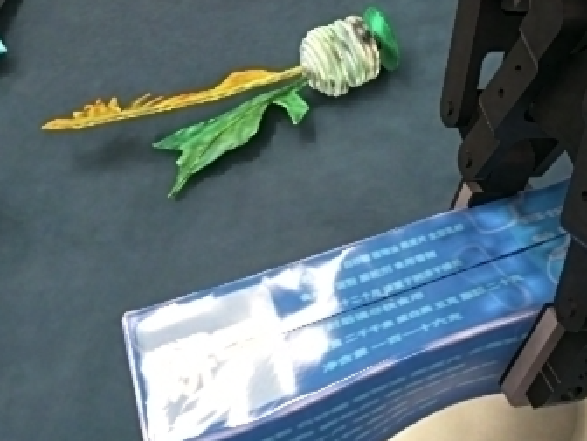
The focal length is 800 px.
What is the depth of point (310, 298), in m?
0.224
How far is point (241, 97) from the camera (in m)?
0.462
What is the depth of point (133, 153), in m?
0.443
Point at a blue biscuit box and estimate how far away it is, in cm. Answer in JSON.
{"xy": [243, 427], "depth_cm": 19.9}
